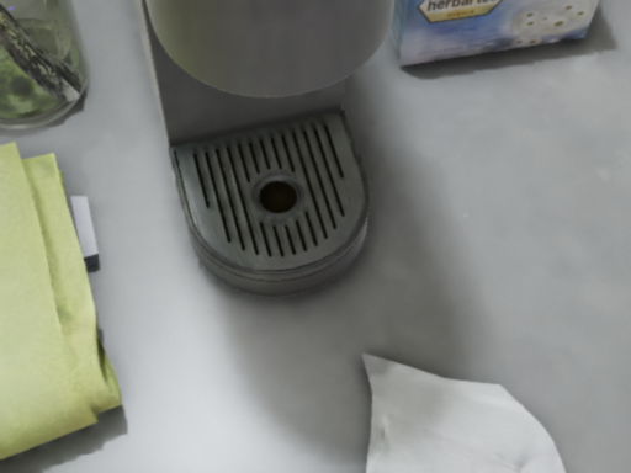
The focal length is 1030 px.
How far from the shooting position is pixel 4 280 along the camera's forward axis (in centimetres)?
56.8

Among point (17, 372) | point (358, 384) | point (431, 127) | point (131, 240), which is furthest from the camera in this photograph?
point (431, 127)

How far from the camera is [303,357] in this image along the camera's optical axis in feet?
1.89

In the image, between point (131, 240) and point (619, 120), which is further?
point (619, 120)

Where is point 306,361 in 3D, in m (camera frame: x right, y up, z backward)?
(-0.005, -0.069, -0.573)

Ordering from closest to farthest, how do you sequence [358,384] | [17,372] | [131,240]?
[17,372] → [358,384] → [131,240]

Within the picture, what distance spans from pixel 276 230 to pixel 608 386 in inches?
8.03

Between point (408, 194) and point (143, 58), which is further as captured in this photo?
point (143, 58)

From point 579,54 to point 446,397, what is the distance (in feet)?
0.85

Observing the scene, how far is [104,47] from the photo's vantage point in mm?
674

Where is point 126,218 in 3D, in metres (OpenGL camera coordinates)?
(-0.112, 0.011, -0.614)

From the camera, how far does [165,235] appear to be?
23.97 inches

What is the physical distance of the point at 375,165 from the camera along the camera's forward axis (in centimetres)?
63.5

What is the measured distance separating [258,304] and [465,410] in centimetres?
13.0

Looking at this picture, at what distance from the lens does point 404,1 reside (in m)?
0.62

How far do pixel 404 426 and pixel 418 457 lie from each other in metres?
0.02

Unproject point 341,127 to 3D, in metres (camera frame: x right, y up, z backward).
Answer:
(0.016, 0.065, -0.612)

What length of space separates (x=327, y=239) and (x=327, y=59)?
0.18 metres

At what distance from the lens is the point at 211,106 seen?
58.1 centimetres

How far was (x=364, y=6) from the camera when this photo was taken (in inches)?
15.51

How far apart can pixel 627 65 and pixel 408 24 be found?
15.4cm

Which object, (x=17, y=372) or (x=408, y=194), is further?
(x=408, y=194)

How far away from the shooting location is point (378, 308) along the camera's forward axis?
59.0 cm
